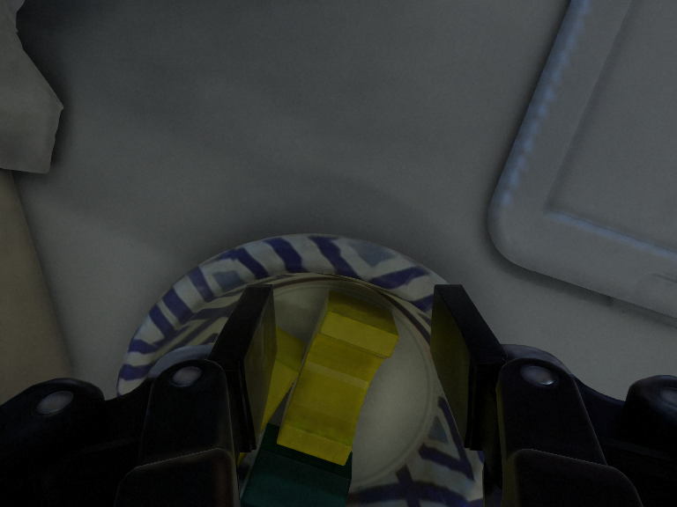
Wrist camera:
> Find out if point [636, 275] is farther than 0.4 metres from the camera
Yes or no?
no
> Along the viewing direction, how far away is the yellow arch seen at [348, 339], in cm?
15.3 centimetres
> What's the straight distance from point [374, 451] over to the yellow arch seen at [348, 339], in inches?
3.0 inches
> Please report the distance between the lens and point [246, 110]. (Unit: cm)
16.8 centimetres
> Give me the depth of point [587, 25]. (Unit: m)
0.149 metres
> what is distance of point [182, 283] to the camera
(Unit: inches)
5.7 inches
